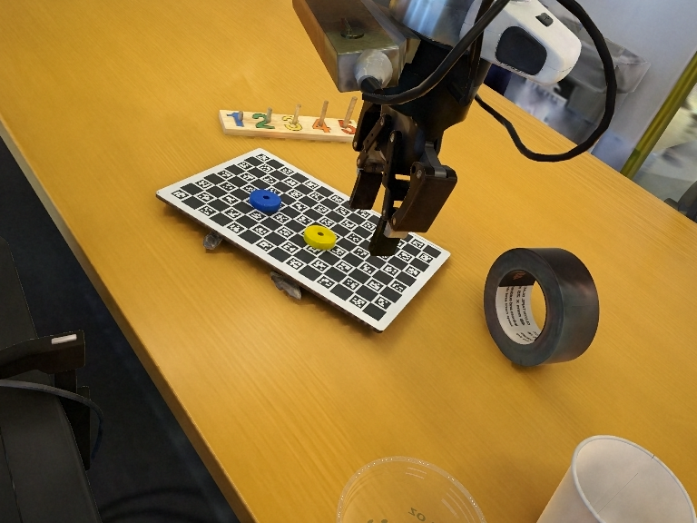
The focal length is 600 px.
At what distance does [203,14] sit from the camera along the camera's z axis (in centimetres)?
117.1

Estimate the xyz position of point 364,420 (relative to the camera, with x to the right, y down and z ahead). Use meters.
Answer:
(0.014, 0.143, 0.542)

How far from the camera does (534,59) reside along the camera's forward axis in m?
0.37

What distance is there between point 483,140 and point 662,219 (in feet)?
1.06

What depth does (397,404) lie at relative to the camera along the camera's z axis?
0.57m

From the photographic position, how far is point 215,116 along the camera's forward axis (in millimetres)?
884

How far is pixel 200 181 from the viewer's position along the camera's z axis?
0.72 m

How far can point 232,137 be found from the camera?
85.2 centimetres

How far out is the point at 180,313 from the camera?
58.1 centimetres

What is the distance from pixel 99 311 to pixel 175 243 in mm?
1321

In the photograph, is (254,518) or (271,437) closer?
(254,518)

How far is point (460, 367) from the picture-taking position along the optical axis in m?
0.62

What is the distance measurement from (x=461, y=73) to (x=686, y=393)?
49.8 centimetres

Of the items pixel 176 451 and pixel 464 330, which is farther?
pixel 176 451

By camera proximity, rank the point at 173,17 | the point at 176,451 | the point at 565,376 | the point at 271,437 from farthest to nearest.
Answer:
the point at 176,451 > the point at 173,17 > the point at 565,376 > the point at 271,437

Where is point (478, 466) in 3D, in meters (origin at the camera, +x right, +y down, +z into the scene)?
(0.115, 0.181, 0.536)

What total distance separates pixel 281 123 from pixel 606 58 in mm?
666
